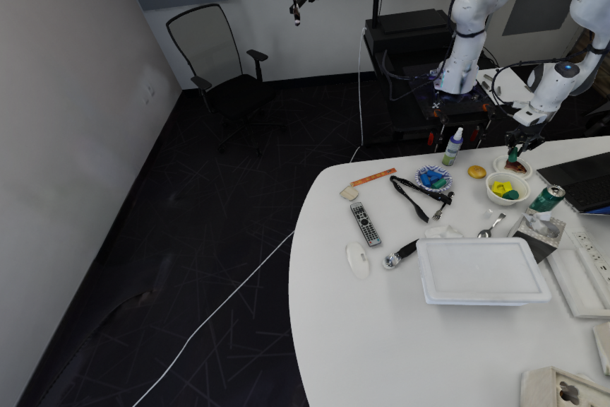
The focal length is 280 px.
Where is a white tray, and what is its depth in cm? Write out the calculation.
Pixel: (570, 278)
Edges: (564, 297), (601, 276)
Size in the image = sqrt((601 - 564)**2 + (297 - 276)**2) = 43 px
Physical size ~ 13.3 cm
Depth = focal length * physical size / size in the image = 280 * 13.3 / 43 = 86.6 cm
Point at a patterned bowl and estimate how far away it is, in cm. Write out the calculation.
Pixel: (417, 176)
Edges: (415, 178), (452, 178)
Size in the image = 452 - 415 = 37 px
Physical size ~ 15.2 cm
Depth = focal length * physical size / size in the image = 280 * 15.2 / 37 = 115.0 cm
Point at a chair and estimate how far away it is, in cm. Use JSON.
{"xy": [232, 97], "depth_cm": 227.6}
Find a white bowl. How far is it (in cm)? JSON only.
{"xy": [522, 185], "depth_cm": 108.2}
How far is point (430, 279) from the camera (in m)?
0.821
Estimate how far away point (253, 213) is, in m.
2.142
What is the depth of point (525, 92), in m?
1.256
